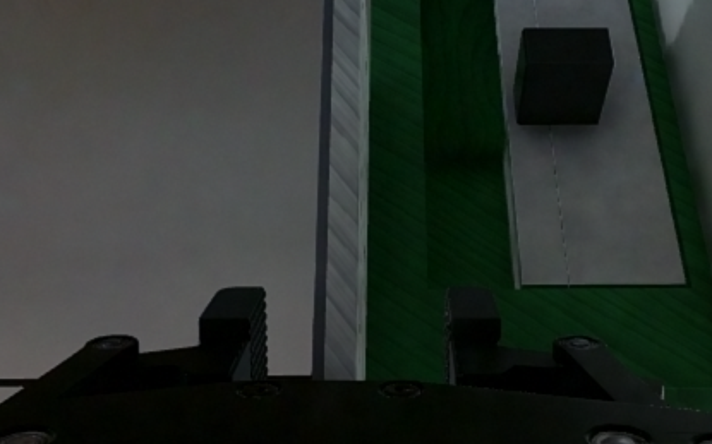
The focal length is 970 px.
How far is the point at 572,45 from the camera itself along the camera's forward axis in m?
0.212

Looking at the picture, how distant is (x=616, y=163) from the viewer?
0.723 feet

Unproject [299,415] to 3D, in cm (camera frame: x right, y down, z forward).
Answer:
(-0.6, 2.1, 10.3)

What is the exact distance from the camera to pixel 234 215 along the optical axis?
2.046ft

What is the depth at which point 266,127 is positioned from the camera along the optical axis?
661 mm

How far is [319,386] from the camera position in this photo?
0.111 metres

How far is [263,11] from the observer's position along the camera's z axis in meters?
0.720

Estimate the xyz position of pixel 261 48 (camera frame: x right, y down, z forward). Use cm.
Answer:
(-6.8, -12.6, 70.0)

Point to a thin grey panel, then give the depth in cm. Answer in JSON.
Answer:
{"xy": [342, 330], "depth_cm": 15.2}

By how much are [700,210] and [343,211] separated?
97mm

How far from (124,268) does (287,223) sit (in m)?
0.104

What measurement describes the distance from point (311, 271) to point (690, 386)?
42.0 centimetres

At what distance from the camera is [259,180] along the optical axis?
63.7 cm

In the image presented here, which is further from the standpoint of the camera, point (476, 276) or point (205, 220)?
point (205, 220)

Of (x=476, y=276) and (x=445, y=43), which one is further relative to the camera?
(x=476, y=276)

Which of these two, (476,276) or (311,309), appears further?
(311,309)

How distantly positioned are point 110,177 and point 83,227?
0.040m

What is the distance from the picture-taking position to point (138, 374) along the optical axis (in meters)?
0.137
